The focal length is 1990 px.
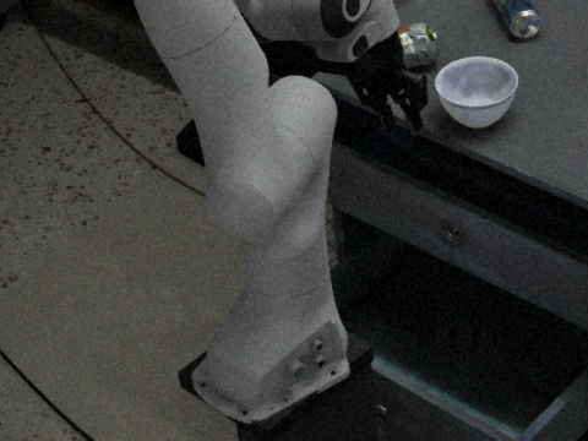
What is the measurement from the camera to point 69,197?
4.375 m

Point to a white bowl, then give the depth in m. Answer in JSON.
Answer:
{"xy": [486, 94], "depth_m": 3.100}

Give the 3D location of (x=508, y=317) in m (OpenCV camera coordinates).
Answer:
(0.367, 0.166, 3.395)

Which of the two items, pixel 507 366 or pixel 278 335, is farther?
pixel 507 366

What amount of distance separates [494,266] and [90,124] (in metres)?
1.676

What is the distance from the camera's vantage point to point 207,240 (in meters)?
4.223

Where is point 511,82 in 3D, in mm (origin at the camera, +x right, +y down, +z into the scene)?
(334, -212, 3060)

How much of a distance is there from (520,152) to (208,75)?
0.780m

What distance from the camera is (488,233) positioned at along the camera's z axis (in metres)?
3.082

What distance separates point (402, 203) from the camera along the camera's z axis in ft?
10.467

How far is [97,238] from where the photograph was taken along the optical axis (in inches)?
167.78

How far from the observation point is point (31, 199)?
14.381ft

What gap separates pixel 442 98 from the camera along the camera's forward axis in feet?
9.919

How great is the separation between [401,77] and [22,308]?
4.917 feet

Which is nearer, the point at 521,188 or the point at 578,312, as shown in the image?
the point at 578,312

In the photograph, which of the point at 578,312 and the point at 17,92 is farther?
the point at 17,92

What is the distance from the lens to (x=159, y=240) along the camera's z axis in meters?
4.237

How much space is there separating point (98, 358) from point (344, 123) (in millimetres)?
965
